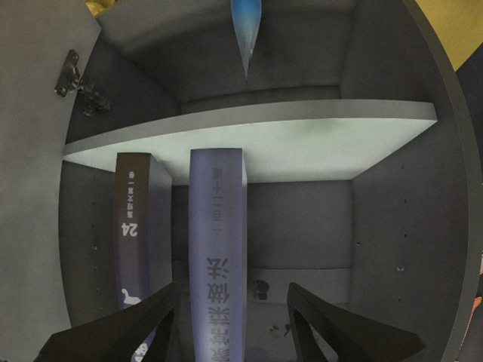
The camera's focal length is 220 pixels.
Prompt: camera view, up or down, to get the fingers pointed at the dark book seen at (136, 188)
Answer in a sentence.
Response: Head up to aim at the dark book seen at (136, 188).

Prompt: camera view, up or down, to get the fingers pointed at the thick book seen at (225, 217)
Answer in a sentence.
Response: Head up to aim at the thick book seen at (225, 217).

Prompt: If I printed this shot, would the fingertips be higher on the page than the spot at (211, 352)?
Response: Yes.

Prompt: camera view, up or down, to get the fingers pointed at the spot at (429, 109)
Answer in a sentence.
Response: Head up to aim at the spot at (429, 109).

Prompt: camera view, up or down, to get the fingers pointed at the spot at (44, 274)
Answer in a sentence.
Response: Head down to aim at the spot at (44, 274).

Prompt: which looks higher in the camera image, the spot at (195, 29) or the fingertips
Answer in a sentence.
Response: In the camera image, the spot at (195, 29) appears higher than the fingertips.

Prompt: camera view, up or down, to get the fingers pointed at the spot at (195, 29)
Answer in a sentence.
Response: Head up to aim at the spot at (195, 29).

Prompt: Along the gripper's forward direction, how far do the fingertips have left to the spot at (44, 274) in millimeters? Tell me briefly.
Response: About 32 millimetres.

